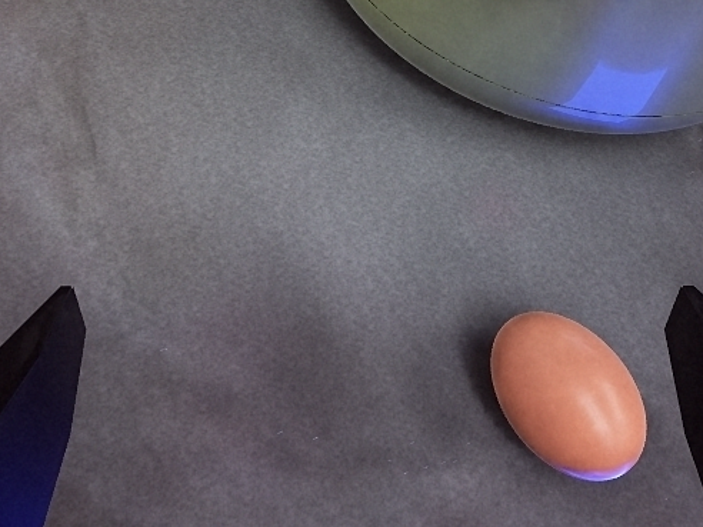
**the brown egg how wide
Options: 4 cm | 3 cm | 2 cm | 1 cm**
4 cm

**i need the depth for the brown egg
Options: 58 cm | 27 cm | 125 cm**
27 cm

